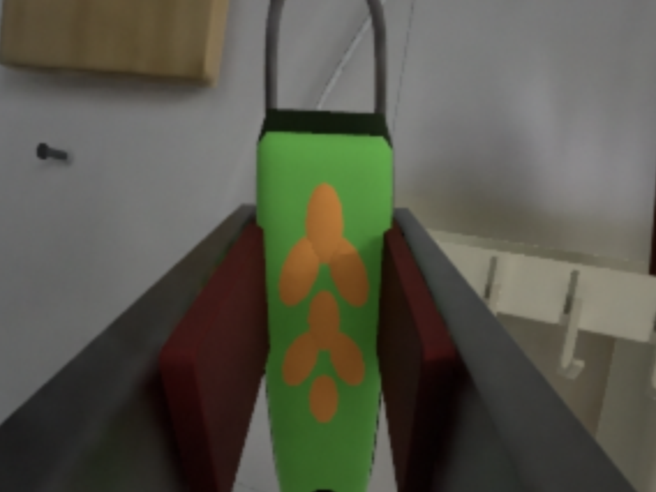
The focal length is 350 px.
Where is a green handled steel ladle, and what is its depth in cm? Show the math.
Pixel: (310, 379)
Opposite edges: (267, 323), (376, 323)
Span in the image = 376 - 267 = 109 px
True span: about 1.9 cm
Distance from the camera = focal length * true span / span in the image = 350 * 1.9 / 109 = 6.1 cm
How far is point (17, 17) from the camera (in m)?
0.341
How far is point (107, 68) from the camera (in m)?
0.317
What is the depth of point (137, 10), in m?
0.307
